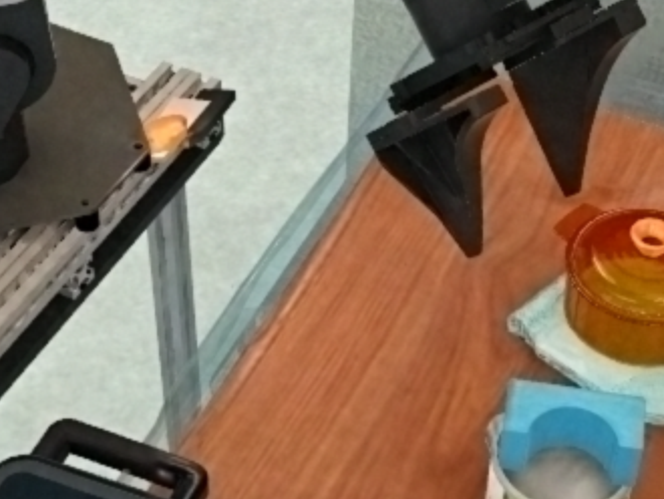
What's the depth of the light blue towel @ (560, 345) in this frame? Report lengths in cm. Digits only.
84
which of the surface at (166, 83) and the blue arch block @ (618, 433) does the camera see from farther away
surface at (166, 83)
Estimate the camera's range to the surface at (63, 73). Report lengths in cm. Digits only.
92
What's the camera depth reading for the surface at (365, 224)? Report lengths in cm. Digits only.
92
Along the viewing direction, how far away is the surface at (174, 246)? Report lengths in cm. Digits only.
103
What's the camera's distance to the surface at (552, 202)? Report lengths in cm. Digits only.
94
is the surface at (409, 246) further away than 200 cm from cam
Nope.
How far does the camera sit from the surface at (550, 244)? Report lengths in cm. Digits only.
91
